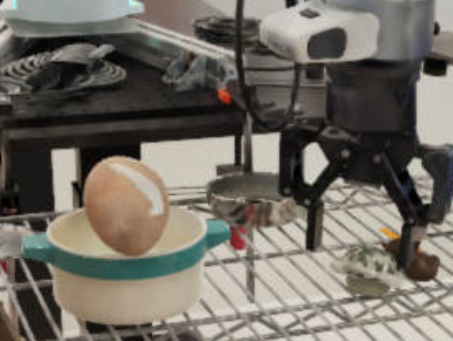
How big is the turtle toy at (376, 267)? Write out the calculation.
Physical size ≈ 4.5 cm
Opposite edges: (347, 284), (394, 258)
Size in pixels = sqrt((394 - 347)^2 + (284 - 258)^2) = 54 px
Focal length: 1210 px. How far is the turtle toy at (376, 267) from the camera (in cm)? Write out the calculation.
Depth = focal length * physical size / size in pixels = 1210 * 4.5 / 54 = 100.8 cm
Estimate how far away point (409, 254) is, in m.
0.98
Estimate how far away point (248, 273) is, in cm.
138.8
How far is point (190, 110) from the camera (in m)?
1.36
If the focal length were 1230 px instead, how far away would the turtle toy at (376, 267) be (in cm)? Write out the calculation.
Depth = focal length * physical size / size in pixels = 1230 * 4.5 / 54 = 102.5 cm
